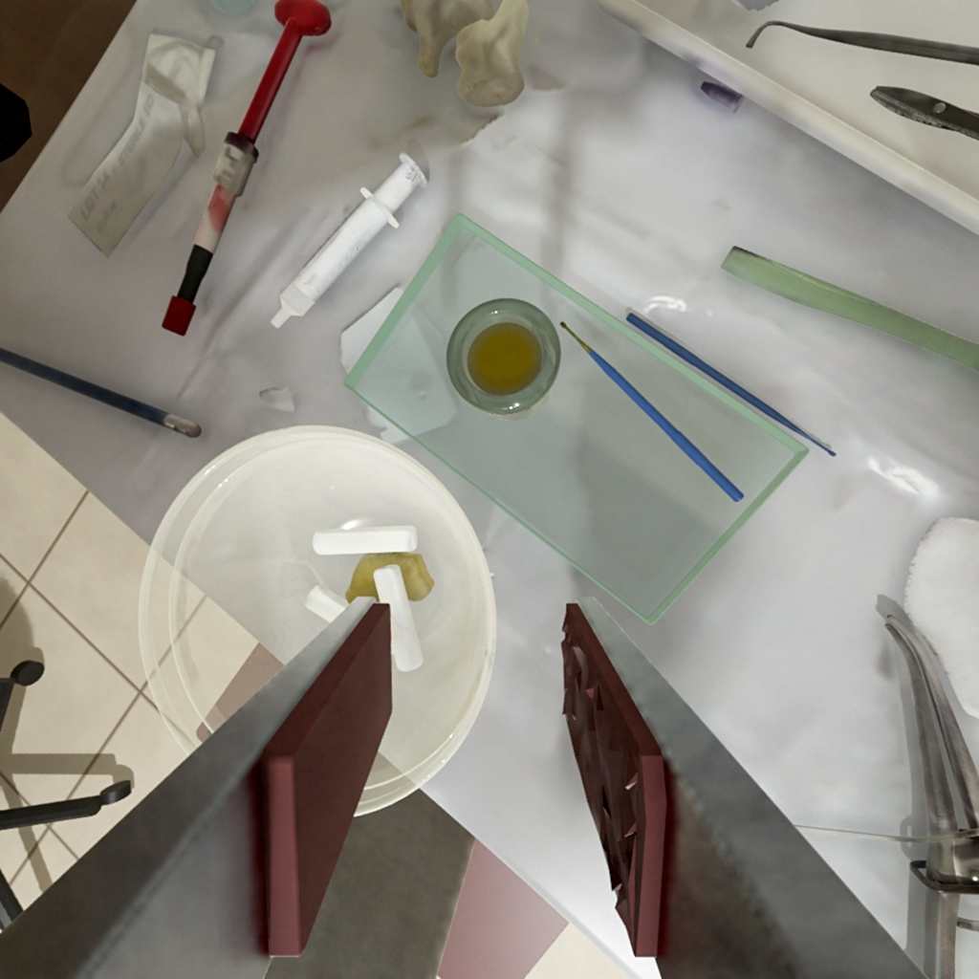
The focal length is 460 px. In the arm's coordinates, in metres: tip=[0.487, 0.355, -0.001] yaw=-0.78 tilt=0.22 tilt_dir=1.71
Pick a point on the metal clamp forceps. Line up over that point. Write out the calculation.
Metal clamp forceps: pixel (927, 737)
Where the gripper would land: (525, 579)
Error right in the image ≈ 0.128 m
Error up in the image ≈ -0.045 m
Image right, in the arm's axes = (cos(yaw), sin(yaw)) = (cos(-0.78), sin(-0.78)) = (0.711, -0.703)
Image up, in the arm's axes = (-sin(yaw), cos(yaw)) = (0.703, 0.711)
Move = error right * image right + error up * image up = 0.128 * (0.711, -0.703) + (-0.045) * (0.703, 0.711) = (0.059, -0.122) m
Goal = tip + move = (0.487, 0.355) + (0.059, -0.122) = (0.546, 0.233) m
Length of the move = sqrt(0.059^2 + (-0.122)^2) = 0.136 m
Lined up before the move (within 0.02 m)? 0.136 >= 0.02, so no
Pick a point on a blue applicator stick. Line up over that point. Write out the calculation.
Blue applicator stick: pixel (657, 334)
Where the gripper would land: (525, 579)
Error right in the image ≈ 0.049 m
Error up in the image ≈ 0.092 m
Image right, in the arm's axes = (cos(yaw), sin(yaw)) = (cos(-0.78), sin(-0.78)) = (0.711, -0.703)
Image up, in the arm's axes = (-sin(yaw), cos(yaw)) = (0.703, 0.711)
Move = error right * image right + error up * image up = 0.049 * (0.711, -0.703) + 0.092 * (0.703, 0.711) = (0.100, 0.031) m
Goal = tip + move = (0.487, 0.355) + (0.100, 0.031) = (0.587, 0.386) m
Length of the move = sqrt(0.100^2 + 0.031^2) = 0.105 m
Lined up before the move (within 0.02 m)? 0.105 >= 0.02, so no
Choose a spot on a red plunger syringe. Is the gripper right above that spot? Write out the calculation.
Red plunger syringe: pixel (232, 172)
Where the gripper would land: (525, 579)
Error right in the image ≈ -0.124 m
Error up in the image ≈ 0.171 m
Image right, in the arm's axes = (cos(yaw), sin(yaw)) = (cos(-0.78), sin(-0.78)) = (0.711, -0.703)
Image up, in the arm's axes = (-sin(yaw), cos(yaw)) = (0.703, 0.711)
Move = error right * image right + error up * image up = -0.124 * (0.711, -0.703) + 0.171 * (0.703, 0.711) = (0.032, 0.209) m
Goal = tip + move = (0.487, 0.355) + (0.032, 0.209) = (0.519, 0.564) m
Length of the move = sqrt(0.032^2 + 0.209^2) = 0.211 m
Lined up (within 0.02 m)? 0.211 >= 0.02, so no
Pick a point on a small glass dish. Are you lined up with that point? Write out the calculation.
Small glass dish: pixel (512, 365)
Where the gripper would land: (525, 579)
Error right in the image ≈ -0.001 m
Error up in the image ≈ 0.074 m
Image right, in the arm's axes = (cos(yaw), sin(yaw)) = (cos(-0.78), sin(-0.78)) = (0.711, -0.703)
Image up, in the arm's axes = (-sin(yaw), cos(yaw)) = (0.703, 0.711)
Move = error right * image right + error up * image up = -0.001 * (0.711, -0.703) + 0.074 * (0.703, 0.711) = (0.051, 0.053) m
Goal = tip + move = (0.487, 0.355) + (0.051, 0.053) = (0.538, 0.408) m
Length of the move = sqrt(0.051^2 + 0.053^2) = 0.074 m
Lined up (within 0.02 m)? 0.074 >= 0.02, so no
